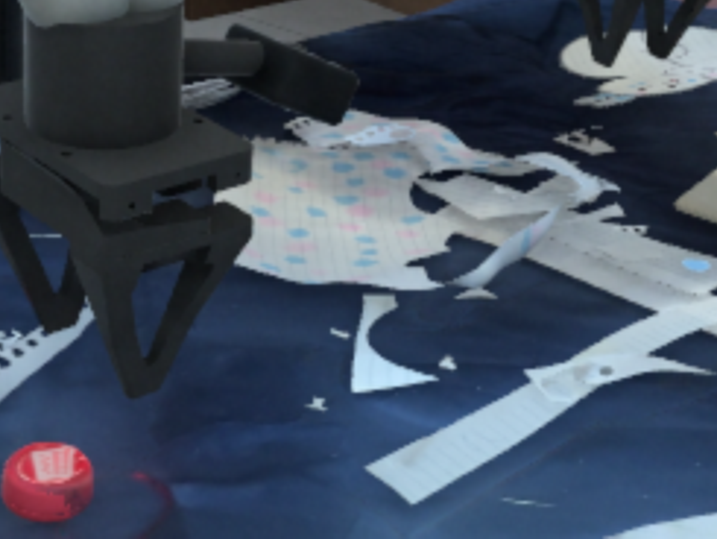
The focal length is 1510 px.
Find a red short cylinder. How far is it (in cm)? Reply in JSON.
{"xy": [54, 478], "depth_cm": 59.4}
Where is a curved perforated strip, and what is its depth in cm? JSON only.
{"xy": [4, 379], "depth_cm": 67.6}
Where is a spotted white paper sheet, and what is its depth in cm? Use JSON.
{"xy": [329, 197], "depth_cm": 86.9}
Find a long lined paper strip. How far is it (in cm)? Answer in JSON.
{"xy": [422, 464], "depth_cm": 63.5}
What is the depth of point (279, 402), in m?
0.68
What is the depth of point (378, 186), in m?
0.88
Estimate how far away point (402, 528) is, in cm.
59.8
